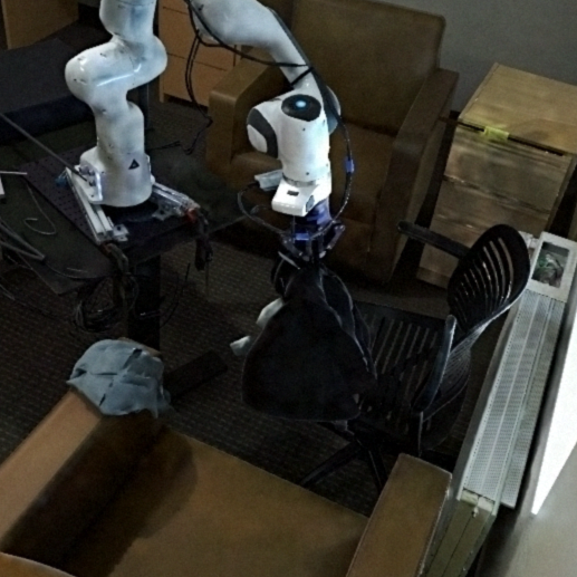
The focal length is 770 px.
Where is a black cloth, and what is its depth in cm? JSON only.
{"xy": [329, 343], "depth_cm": 155.6}
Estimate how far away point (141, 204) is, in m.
2.006
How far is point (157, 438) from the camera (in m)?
1.841
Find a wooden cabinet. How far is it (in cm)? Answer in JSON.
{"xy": [551, 132], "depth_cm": 259.3}
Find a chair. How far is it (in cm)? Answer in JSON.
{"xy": [434, 400], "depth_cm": 167.7}
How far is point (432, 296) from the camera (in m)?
3.008
